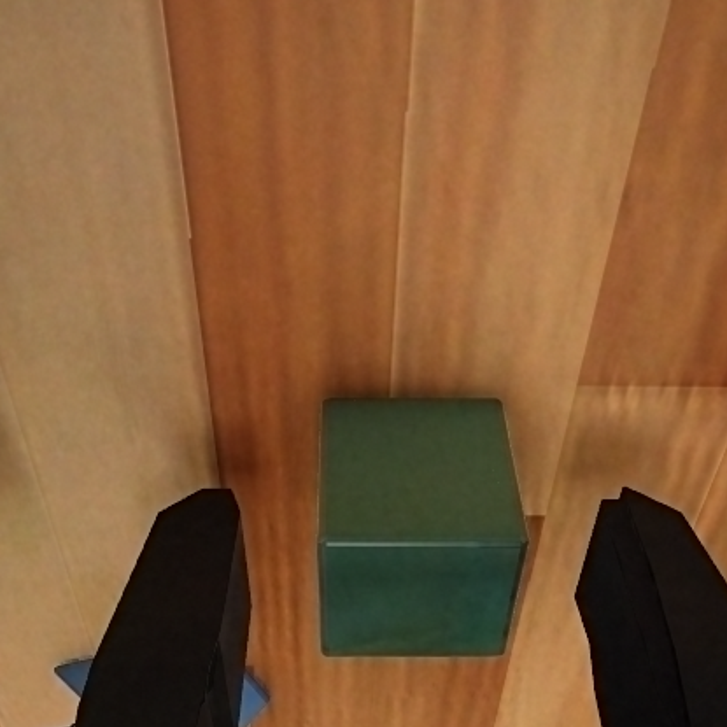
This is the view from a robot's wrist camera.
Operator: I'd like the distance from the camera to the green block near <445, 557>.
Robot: around 124 mm
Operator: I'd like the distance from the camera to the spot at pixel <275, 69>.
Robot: around 111 mm
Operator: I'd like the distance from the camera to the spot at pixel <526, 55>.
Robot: around 110 mm
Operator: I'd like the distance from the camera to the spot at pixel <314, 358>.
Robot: around 140 mm
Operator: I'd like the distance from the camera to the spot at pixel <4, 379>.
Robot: around 142 mm
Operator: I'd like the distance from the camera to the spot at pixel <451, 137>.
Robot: around 117 mm
